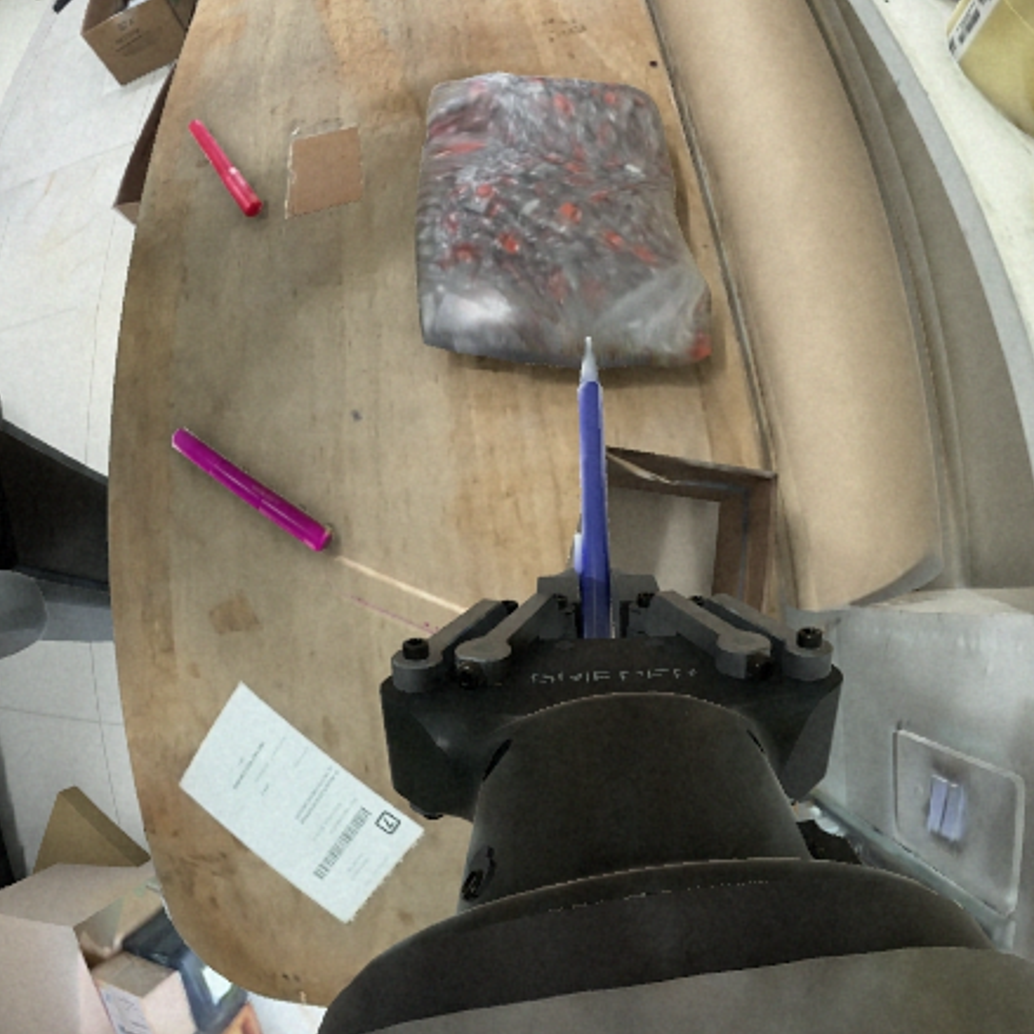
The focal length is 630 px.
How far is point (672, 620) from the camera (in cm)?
14.2
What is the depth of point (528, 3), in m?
0.473
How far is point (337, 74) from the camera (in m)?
0.457
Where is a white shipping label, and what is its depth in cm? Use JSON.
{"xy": [283, 778], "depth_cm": 34.0}
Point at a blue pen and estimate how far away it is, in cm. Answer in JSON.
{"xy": [590, 585], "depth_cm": 21.3}
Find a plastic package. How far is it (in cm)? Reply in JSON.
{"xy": [597, 250], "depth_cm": 36.2}
